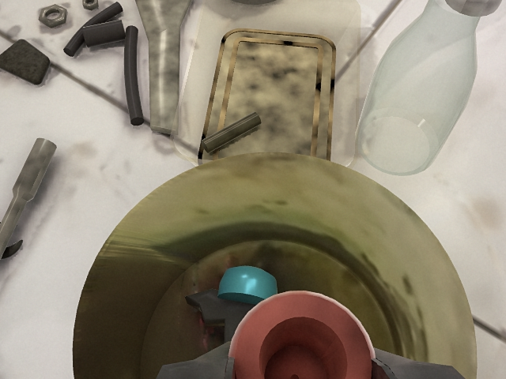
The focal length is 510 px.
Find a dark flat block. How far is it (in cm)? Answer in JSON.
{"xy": [22, 59], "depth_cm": 38.5}
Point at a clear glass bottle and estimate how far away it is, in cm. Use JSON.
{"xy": [421, 115], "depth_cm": 28.6}
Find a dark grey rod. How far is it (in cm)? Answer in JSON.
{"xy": [209, 141], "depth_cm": 34.5}
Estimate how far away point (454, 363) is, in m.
0.215
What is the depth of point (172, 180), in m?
0.241
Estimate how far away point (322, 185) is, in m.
0.260
